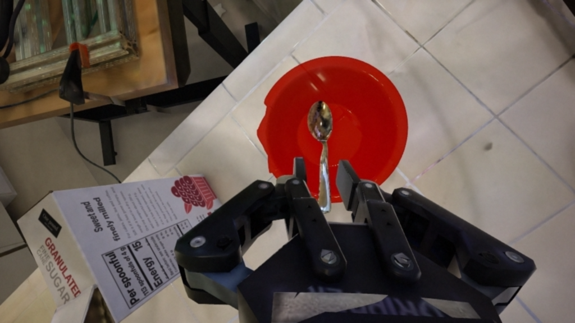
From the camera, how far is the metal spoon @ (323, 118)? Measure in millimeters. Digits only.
263
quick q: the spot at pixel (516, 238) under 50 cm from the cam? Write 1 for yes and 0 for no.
1
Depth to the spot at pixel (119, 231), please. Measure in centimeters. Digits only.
16.3
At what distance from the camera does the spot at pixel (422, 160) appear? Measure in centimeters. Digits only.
24.8
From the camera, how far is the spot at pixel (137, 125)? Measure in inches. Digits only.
55.6
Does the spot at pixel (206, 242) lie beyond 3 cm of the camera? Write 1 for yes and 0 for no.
1
